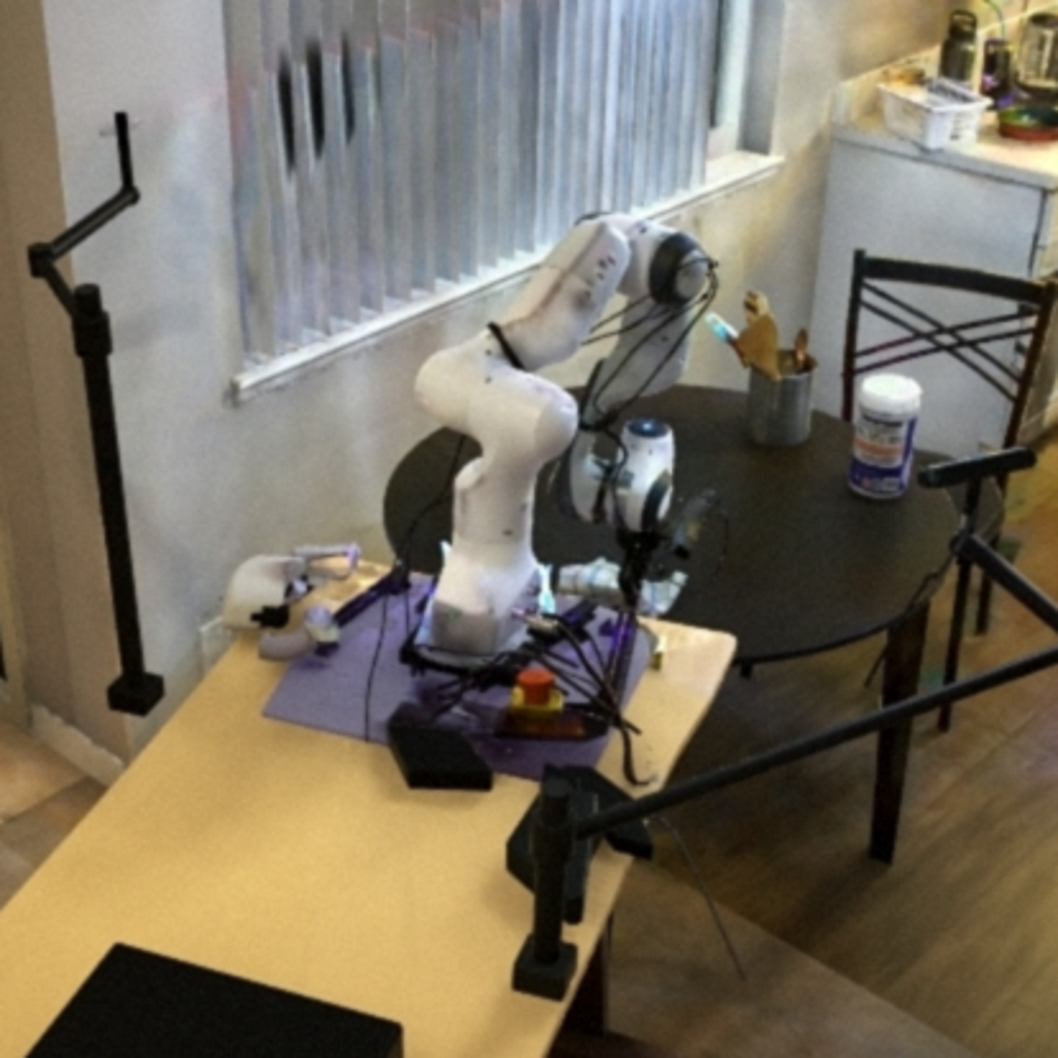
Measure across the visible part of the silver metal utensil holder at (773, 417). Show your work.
Real size ≈ 20.0 cm
Edge pixels: (773, 446), (785, 350)
Apparent size = √((785 − 773)² + (446 − 350)²) = 97 px
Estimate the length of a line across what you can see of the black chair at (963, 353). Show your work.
Real size ≈ 42.6 cm
Edge pixels: (845, 334), (1037, 365)
Apparent size = √((1037 − 845)² + (365 − 334)²) = 194 px
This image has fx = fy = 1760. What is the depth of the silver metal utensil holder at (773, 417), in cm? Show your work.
Depth = focal length × real size / apparent size = 1760 × 20.0 / 97 = 362.9 cm
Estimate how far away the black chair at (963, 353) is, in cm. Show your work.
Depth = focal length × real size / apparent size = 1760 × 42.6 / 194 = 386.5 cm
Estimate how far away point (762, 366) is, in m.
3.386
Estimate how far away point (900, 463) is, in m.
3.268
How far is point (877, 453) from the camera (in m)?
3.258
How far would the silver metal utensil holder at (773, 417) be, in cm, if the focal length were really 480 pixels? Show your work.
Depth = focal length × real size / apparent size = 480 × 20.0 / 97 = 99.0 cm
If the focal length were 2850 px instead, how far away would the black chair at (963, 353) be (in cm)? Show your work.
Depth = focal length × real size / apparent size = 2850 × 42.6 / 194 = 625.8 cm
